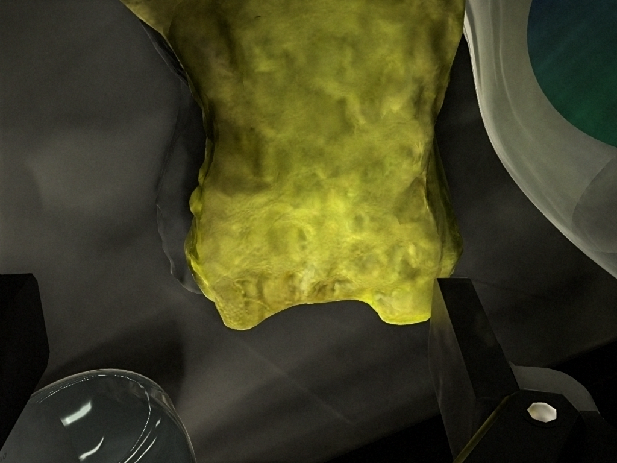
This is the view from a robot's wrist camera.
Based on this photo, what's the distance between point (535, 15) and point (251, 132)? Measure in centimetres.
5.5
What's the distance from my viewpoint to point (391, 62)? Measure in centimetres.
13.8
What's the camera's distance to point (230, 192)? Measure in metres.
0.145
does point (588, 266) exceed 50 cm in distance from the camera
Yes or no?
No
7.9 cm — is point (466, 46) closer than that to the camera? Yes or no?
No
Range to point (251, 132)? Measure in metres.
0.142
